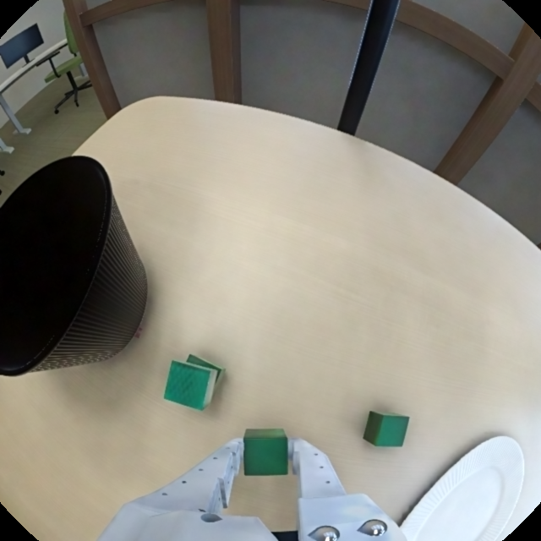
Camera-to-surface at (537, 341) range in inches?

Roughly 6.0 inches

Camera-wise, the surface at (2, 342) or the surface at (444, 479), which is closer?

The surface at (2, 342)

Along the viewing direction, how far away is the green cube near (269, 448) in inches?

Roughly 3.6 inches

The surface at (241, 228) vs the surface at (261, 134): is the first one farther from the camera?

No

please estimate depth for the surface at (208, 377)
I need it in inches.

Roughly 4.1 inches

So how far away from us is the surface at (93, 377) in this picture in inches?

Roughly 5.2 inches

